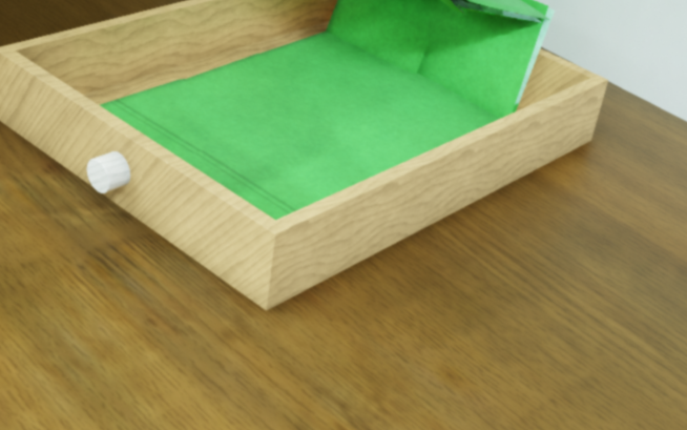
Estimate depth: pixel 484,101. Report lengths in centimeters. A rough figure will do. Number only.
70

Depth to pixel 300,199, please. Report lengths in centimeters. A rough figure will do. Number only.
58

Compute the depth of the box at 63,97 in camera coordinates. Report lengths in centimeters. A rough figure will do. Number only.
58

